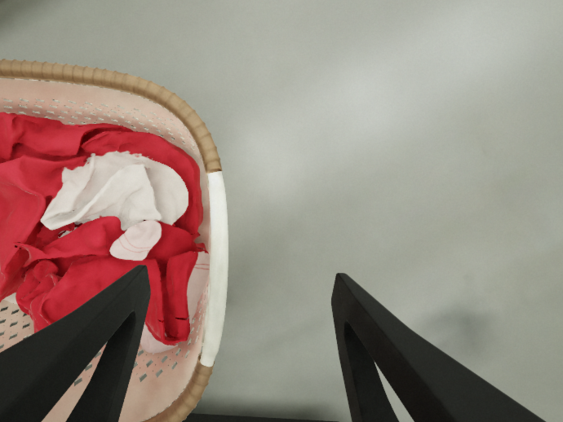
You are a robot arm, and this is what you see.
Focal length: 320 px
| the spot at pixel (440, 160) lateral side relative to the gripper | Right. |
| the spot at pixel (236, 292) offset from fingertips | Left by 0.009 m / down by 0.184 m / forward by 0.166 m. |
| the spot at pixel (322, 382) offset from fingertips | Right by 0.086 m / down by 0.268 m / forward by 0.125 m. |
| the spot at pixel (440, 160) z-depth | 0.335 m. |
